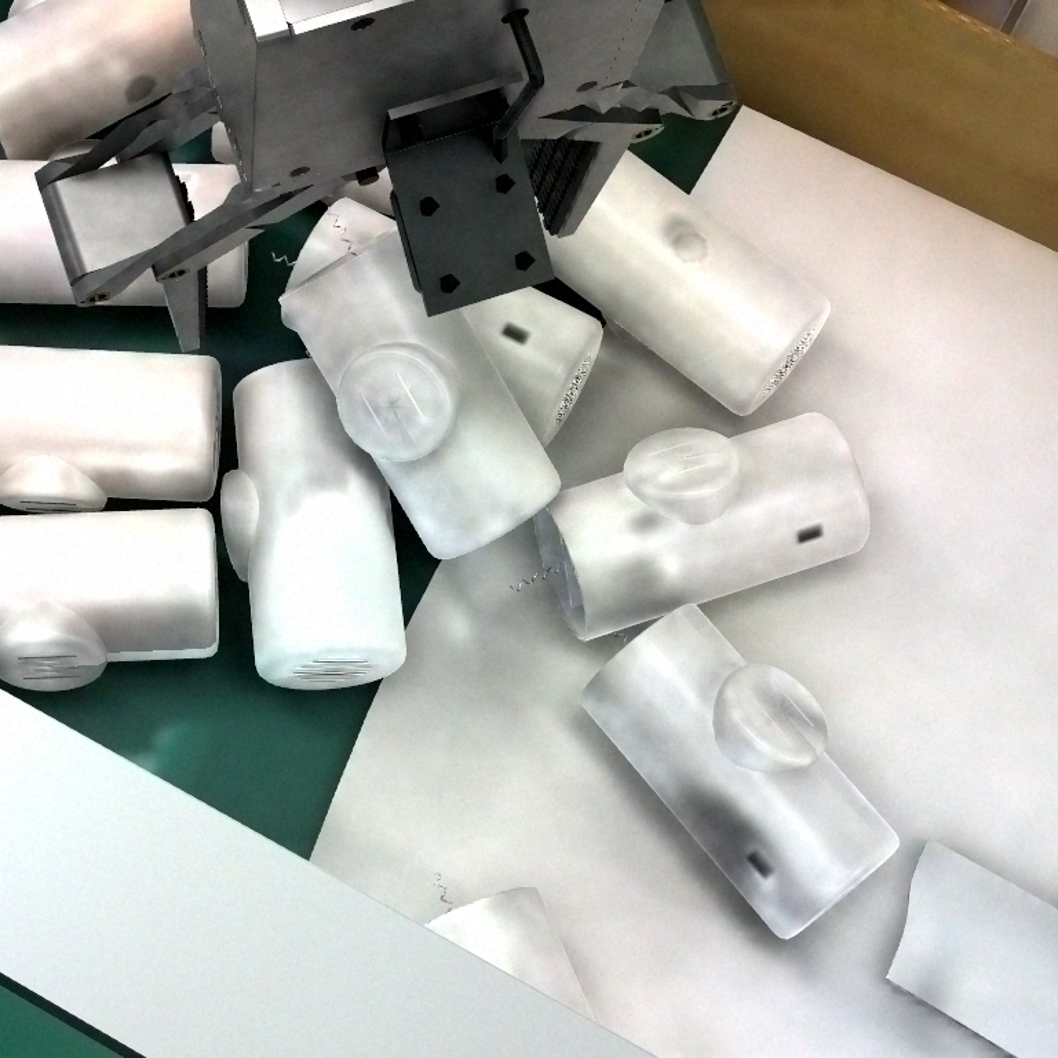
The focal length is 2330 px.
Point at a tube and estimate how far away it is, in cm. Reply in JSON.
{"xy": [460, 426], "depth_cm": 67.3}
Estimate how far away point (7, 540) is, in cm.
68.4
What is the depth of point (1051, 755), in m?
0.706
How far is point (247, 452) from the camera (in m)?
0.705
